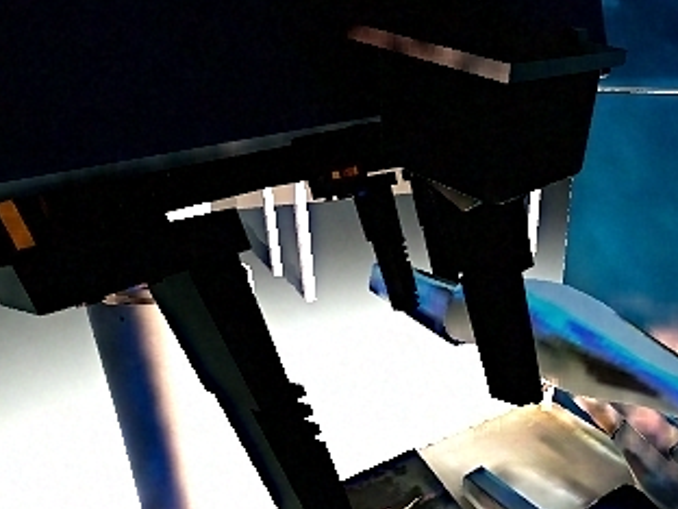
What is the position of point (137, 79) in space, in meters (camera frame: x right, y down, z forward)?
(-0.020, -0.018, 0.076)

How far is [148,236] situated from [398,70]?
0.129 feet

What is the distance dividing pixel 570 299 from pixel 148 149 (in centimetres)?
18.2

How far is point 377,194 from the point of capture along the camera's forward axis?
27.1 centimetres

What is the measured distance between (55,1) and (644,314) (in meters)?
0.399

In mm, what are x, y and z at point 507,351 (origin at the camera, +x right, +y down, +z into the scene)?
(46, 26, 133)

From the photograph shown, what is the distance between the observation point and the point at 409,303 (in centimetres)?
28.0

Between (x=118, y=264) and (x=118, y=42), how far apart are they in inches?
0.98

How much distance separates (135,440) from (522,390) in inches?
24.16

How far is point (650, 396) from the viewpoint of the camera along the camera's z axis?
16.9 centimetres

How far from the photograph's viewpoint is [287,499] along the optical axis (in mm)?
104

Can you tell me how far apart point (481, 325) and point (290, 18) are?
0.278ft

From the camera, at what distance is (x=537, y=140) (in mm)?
71

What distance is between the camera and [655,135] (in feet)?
1.134

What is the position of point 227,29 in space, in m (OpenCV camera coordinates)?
(-0.011, -0.027, 0.082)

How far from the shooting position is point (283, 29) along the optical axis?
86mm

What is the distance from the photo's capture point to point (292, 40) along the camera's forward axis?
0.282 ft

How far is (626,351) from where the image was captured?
18.1cm
